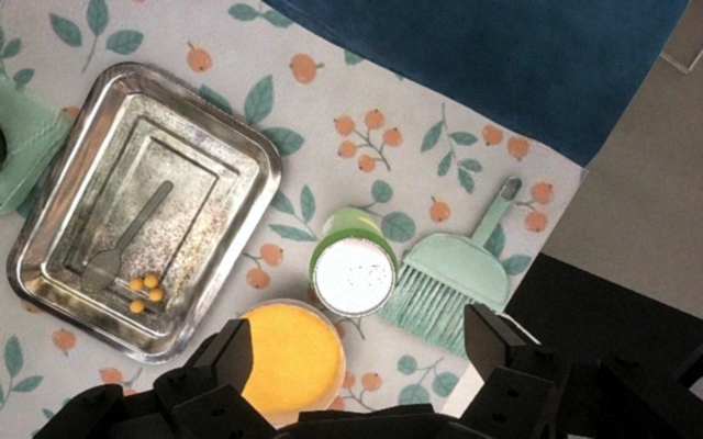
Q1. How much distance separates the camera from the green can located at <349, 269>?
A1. 22.2 cm.

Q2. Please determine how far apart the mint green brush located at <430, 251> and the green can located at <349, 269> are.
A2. 15.8 cm.

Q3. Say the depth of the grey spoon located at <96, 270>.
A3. 35.7 cm.

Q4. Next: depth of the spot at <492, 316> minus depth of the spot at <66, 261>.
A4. -23.0 cm.

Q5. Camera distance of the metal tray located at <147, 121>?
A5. 34.1 cm.

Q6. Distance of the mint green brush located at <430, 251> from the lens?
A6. 35.8 cm.

